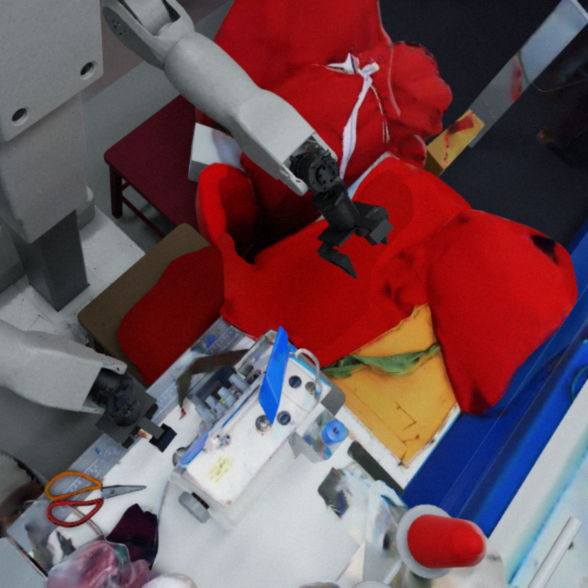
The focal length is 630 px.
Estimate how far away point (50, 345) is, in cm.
97.1
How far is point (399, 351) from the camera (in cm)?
142.4
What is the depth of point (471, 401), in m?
1.403
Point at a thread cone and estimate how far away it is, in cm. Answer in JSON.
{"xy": [435, 541], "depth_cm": 79.7}
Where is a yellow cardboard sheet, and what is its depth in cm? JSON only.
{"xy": [417, 418], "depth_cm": 137.9}
